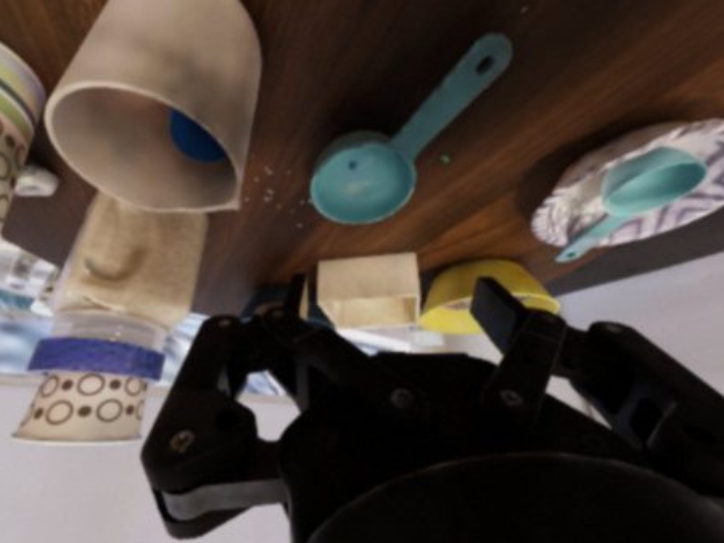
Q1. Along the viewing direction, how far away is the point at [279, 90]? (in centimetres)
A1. Around 21.5 cm

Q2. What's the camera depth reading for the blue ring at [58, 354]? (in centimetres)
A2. Around 20.8 cm

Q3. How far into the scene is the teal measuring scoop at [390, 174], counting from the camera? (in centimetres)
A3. Around 27.5 cm

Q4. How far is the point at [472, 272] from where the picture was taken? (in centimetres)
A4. Around 42.6 cm

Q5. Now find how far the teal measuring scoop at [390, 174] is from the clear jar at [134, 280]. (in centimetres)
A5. Around 23.4 cm

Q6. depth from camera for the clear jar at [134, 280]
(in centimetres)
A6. Around 24.2 cm

